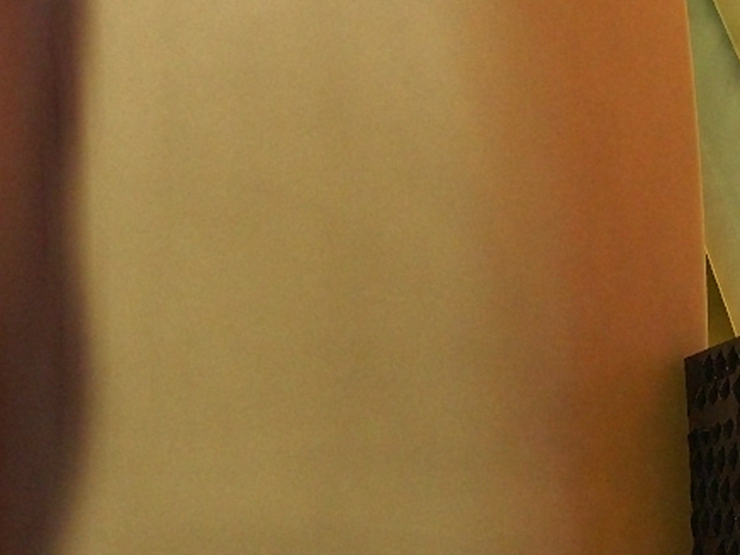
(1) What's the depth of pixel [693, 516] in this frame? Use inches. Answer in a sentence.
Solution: Pixel [693, 516] appears at a camera distance of 2.5 in.
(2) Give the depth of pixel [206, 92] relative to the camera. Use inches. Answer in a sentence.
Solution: The camera depth at pixel [206, 92] is 2.2 in.
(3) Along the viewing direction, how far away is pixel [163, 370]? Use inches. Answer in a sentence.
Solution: Pixel [163, 370] is at a depth of 2.2 in.
